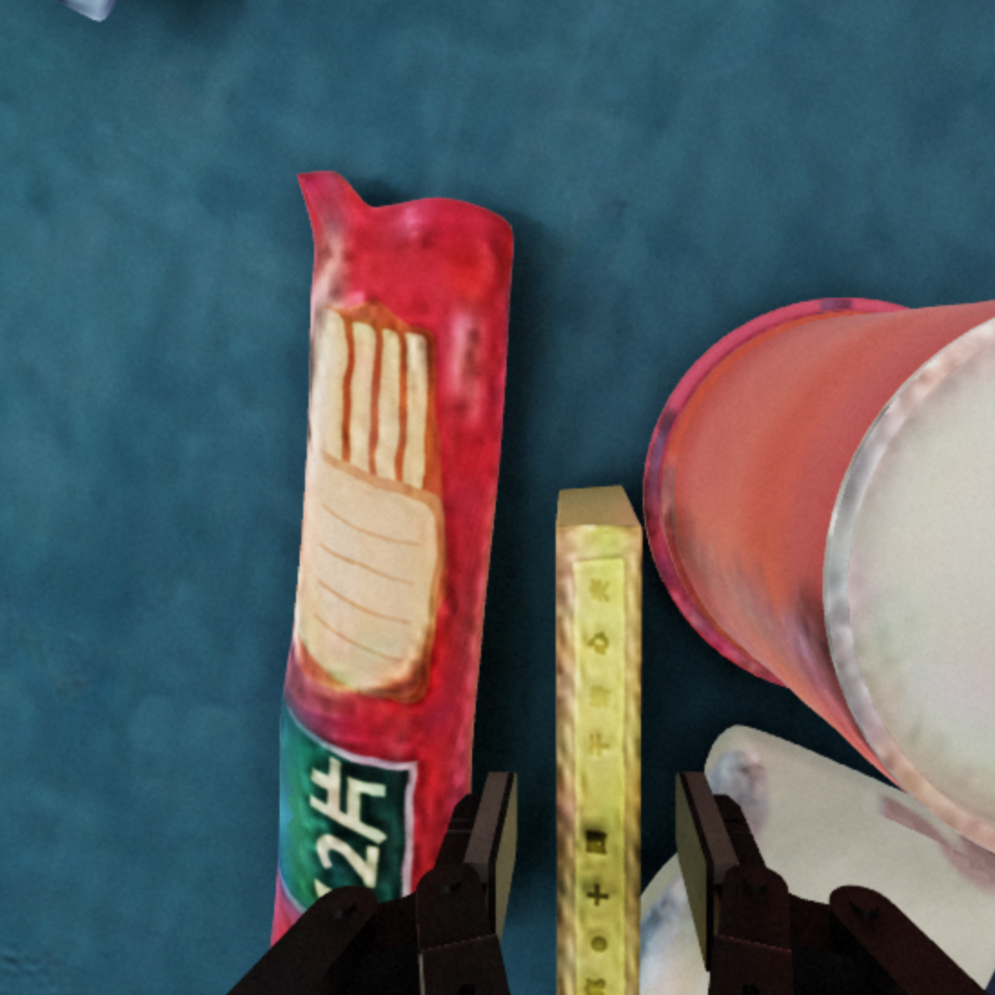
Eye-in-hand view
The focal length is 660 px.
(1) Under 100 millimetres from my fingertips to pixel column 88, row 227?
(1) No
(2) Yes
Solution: 1
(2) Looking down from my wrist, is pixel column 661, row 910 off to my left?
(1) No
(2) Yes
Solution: 1
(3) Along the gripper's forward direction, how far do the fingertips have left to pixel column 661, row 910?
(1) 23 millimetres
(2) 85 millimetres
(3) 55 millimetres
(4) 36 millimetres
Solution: 1
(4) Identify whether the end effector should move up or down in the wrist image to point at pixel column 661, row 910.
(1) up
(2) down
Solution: 2
